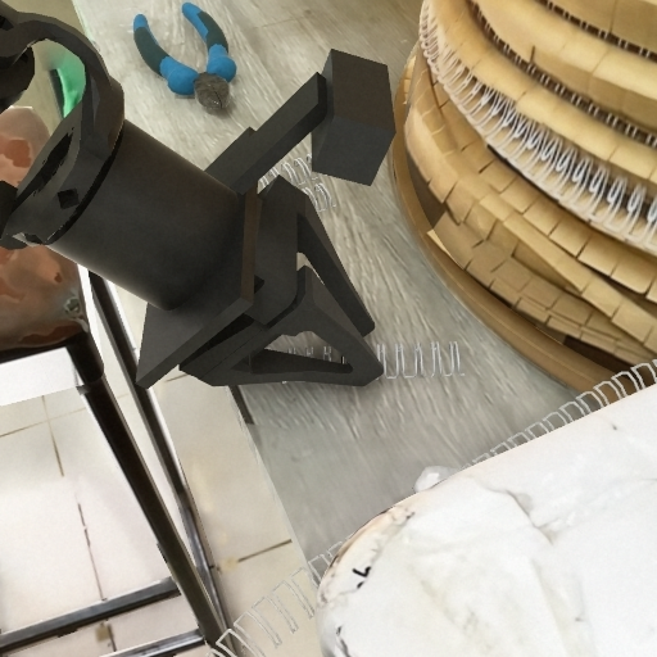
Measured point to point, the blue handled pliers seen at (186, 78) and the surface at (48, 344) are nine inches apart.
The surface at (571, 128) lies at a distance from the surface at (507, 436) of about five inches.
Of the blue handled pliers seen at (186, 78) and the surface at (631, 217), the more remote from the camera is the blue handled pliers seen at (186, 78).
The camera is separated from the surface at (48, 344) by twenty-six inches.
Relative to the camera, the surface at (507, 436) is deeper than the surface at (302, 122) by three inches.
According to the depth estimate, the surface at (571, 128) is fourteen inches from the camera.
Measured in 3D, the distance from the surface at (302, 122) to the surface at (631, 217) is six inches.
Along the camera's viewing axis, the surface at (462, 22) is sixteen inches out.
